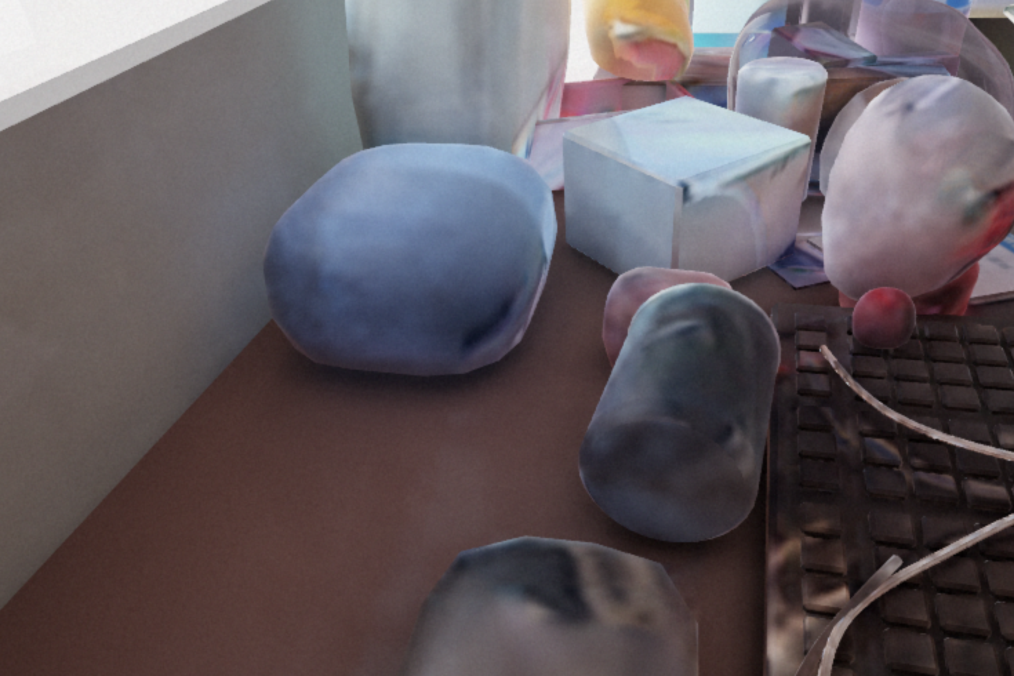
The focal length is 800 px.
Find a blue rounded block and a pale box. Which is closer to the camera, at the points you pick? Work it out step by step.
Blue rounded block: at (340, 273), depth ≈ 39.4 cm
Pale box: at (640, 166), depth ≈ 45.6 cm
Depths: 39.4 < 45.6
Answer: blue rounded block
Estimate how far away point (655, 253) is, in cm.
47.1
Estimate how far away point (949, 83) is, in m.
0.39
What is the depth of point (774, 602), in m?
0.29
